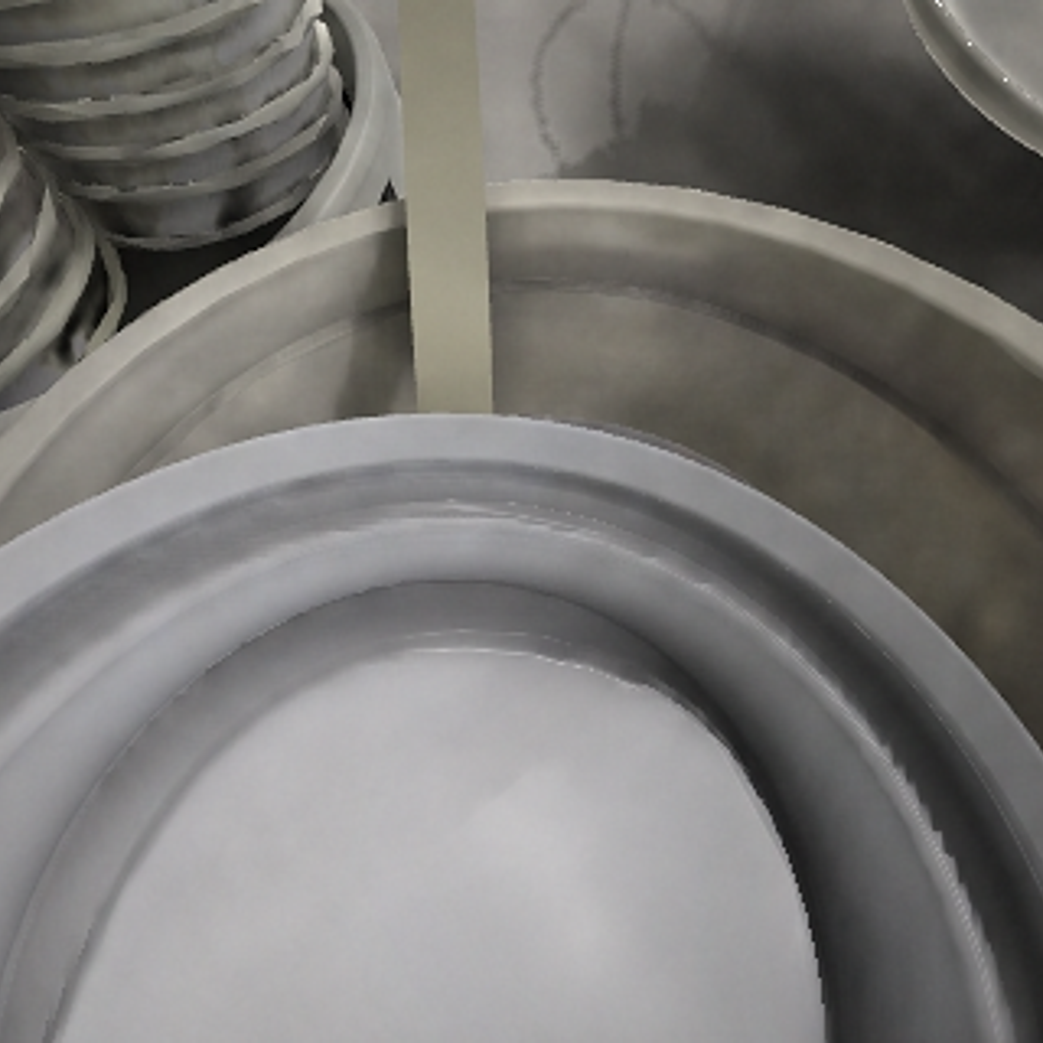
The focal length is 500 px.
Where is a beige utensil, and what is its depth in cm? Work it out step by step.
Pixel: (457, 138)
Edges: (407, 208), (485, 205)
Size in the image = sqrt((485 - 407)**2 + (208 - 205)**2) = 78 px
Physical size ~ 1.1 cm
Distance from the camera = focal length * physical size / size in the image = 500 * 1.1 / 78 = 7.1 cm
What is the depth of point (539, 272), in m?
0.084
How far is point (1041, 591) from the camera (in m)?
0.063
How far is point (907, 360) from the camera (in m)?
0.069
